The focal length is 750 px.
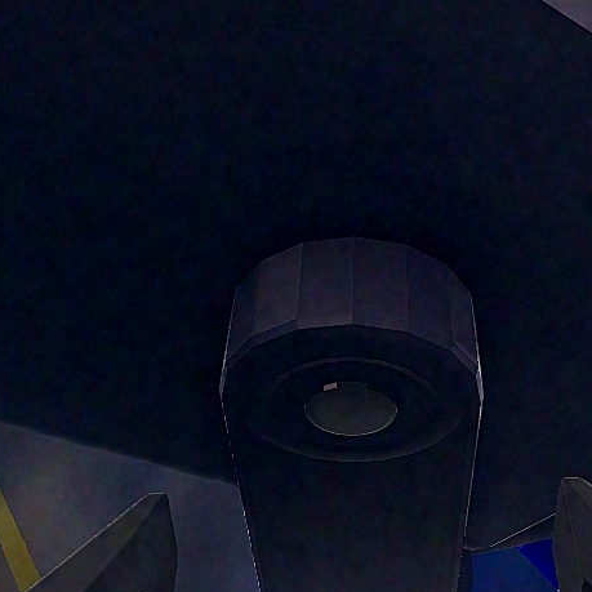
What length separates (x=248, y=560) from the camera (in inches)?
47.04

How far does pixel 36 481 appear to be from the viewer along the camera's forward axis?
1.742 m

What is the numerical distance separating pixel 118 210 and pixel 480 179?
1.59 inches

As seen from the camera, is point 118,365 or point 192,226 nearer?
point 192,226

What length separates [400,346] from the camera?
7.8 centimetres

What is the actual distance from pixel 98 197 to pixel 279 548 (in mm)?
67

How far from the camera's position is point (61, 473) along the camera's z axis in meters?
1.695

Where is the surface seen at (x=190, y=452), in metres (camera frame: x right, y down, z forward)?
(-0.018, 0.027, 0.128)

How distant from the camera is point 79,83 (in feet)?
0.241

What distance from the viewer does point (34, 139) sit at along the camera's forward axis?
0.260ft

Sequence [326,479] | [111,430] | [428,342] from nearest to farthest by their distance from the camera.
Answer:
1. [428,342]
2. [326,479]
3. [111,430]

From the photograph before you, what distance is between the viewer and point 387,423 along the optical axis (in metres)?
0.088

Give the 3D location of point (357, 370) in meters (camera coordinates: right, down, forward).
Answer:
(0.007, 0.008, 0.082)

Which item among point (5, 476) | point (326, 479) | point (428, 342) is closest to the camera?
point (428, 342)

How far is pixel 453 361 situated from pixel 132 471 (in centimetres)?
153.4

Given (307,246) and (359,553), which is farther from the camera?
(359,553)

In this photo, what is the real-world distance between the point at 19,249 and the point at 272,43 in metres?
0.043

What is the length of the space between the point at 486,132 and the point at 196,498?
1.356m

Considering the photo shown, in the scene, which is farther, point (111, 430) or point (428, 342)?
point (111, 430)

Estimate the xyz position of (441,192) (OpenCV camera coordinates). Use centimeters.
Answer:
(1.6, -1.1, 8.0)

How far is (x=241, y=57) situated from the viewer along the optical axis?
70 millimetres

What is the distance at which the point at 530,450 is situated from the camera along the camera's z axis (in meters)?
0.121
